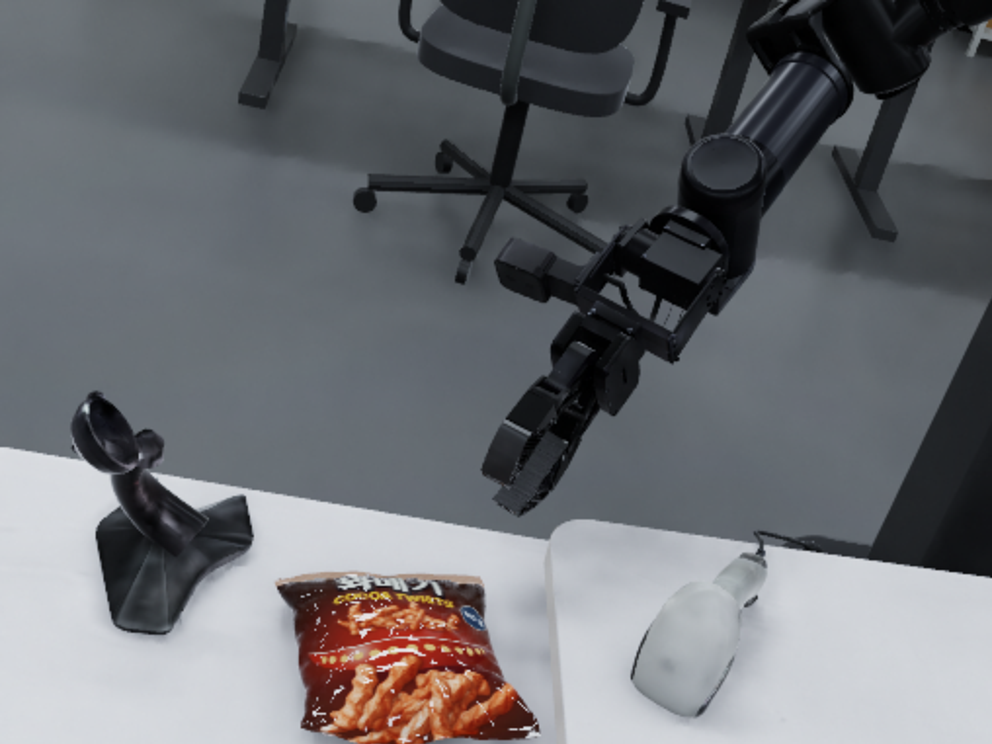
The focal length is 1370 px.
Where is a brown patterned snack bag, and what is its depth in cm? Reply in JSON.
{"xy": [393, 678], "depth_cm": 96.8}
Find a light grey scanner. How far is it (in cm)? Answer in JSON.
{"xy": [664, 664], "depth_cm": 102.2}
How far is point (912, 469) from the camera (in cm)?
187.0
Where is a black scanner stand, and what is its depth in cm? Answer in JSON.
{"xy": [145, 537], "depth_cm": 106.3}
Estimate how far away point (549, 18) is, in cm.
286.2
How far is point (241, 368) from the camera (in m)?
2.60
